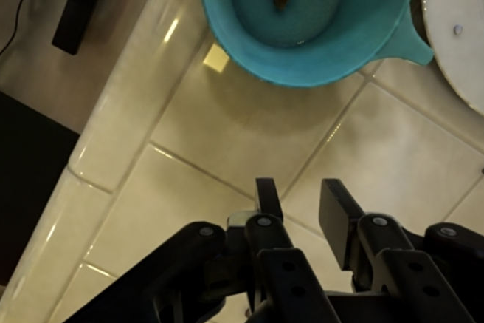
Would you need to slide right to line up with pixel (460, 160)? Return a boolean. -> true
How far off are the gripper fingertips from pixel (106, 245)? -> Pixel (106, 245) is located 18.0 centimetres from the end effector's fingertips.
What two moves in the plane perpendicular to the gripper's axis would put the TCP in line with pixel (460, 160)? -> To center pixel (460, 160) on the tool axis, the gripper moves 13.4 centimetres to the right and 1.8 centimetres down.
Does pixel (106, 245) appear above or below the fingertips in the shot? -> Pixel (106, 245) appears below the fingertips in the shot.
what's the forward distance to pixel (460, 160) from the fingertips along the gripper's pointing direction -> The forward distance from the fingertips along the gripper's pointing direction to pixel (460, 160) is 10.3 centimetres.
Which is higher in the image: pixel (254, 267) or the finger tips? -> The finger tips are higher in the image.
